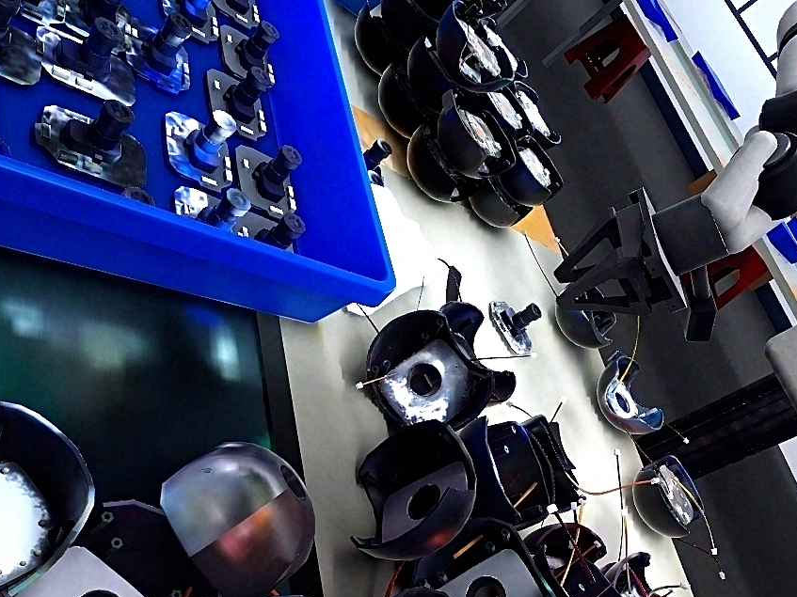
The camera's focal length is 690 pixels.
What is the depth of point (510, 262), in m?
0.741
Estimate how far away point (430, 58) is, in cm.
62.2
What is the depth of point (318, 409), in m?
0.426
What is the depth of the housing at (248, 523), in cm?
31.7
